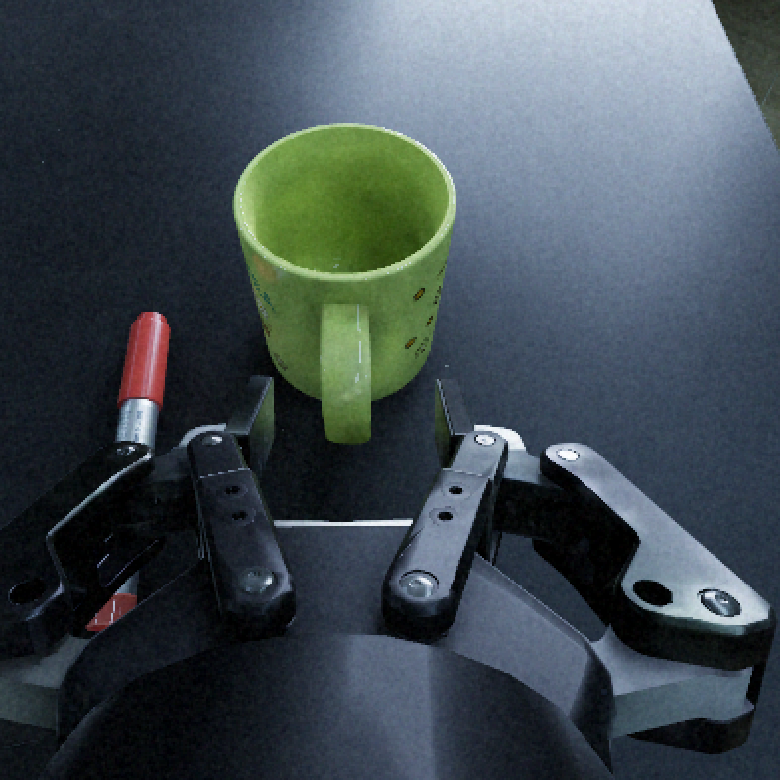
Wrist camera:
> In the wrist view, how should the gripper be shifted to sit in line with the yellow green mug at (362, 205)? Measure in mm. Number only. Count right and down as positive.
[+2, -49]
> Which is closer to the end-of-arm tool, point (185, 342) or point (338, 356)?
point (338, 356)
> Do you know how far the fingertips are from point (427, 80)? Measure in mm. Number only.
319
